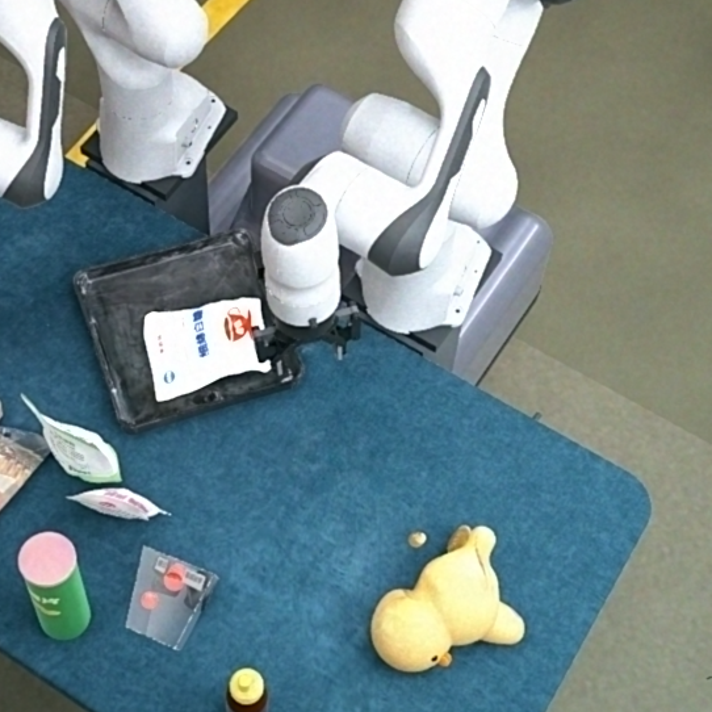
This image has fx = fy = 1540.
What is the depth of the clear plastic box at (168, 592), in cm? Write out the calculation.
Physical size ≈ 11.3 cm
Opposite edges: (150, 638), (181, 561)
Size in pixels = √((181 - 150)² + (638 - 561)²) = 83 px
Depth = focal length · physical size / size in pixels = 1540 · 11.3 / 83 = 209.7 cm
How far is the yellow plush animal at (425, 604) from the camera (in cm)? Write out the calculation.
Physical size ≈ 17.5 cm
Opposite edges: (371, 623), (496, 581)
Size in pixels = √((496 - 371)² + (623 - 581)²) = 132 px
Depth = focal length · physical size / size in pixels = 1540 · 17.5 / 132 = 204.2 cm
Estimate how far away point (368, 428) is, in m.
2.246
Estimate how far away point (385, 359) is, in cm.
230.6
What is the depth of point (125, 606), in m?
2.103
